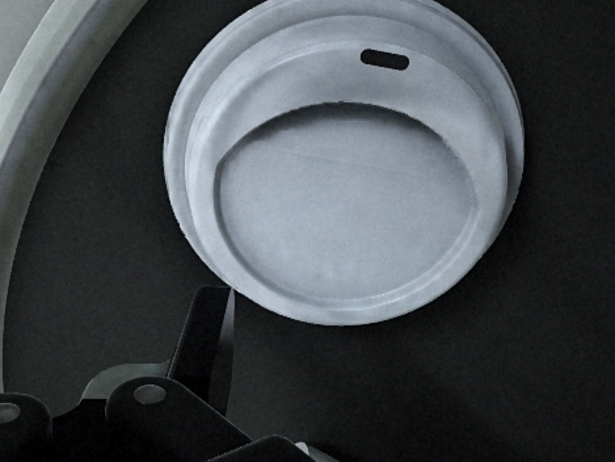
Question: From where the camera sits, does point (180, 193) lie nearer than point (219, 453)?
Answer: No.

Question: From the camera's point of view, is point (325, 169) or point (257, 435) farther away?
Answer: Point (257, 435).

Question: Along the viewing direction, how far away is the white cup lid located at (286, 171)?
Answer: 19.1 centimetres.

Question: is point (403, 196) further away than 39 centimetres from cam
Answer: No.

